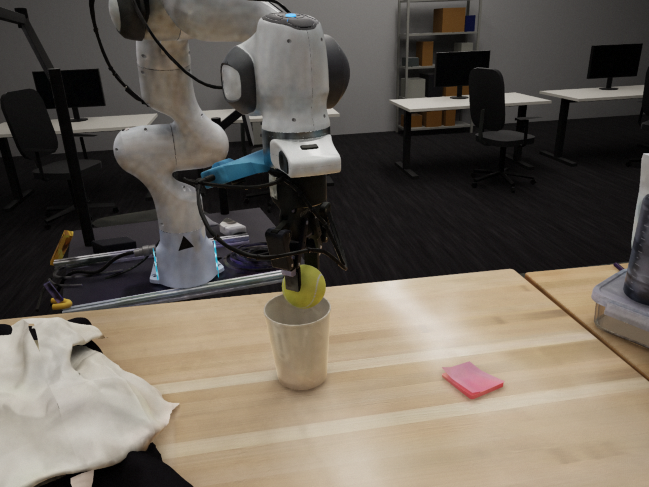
**depth check: the spot at 19,390 vs the spot at 217,146, which is farther**
spot at 217,146

**At what distance from the camera does the white cup seen at 296,334 appear in cm? Just the number.**
72.8

**Which one is more in the foreground, the spot at 250,217 or the spot at 110,1?**
spot at 110,1

**Depth of the spot at 160,362 from the viewer in cm? Just the number.**
85.0

**How far is the spot at 456,424 from me, looking through this camera in cm? Just the number.**
70.8

**Depth estimate for the spot at 346,473, please. Measure in cm. Just the number.**
63.3

**Tell me the distance between the spot at 456,424 and the white cup seen at 296,334. Measure in cm. Just the number.**
25.1

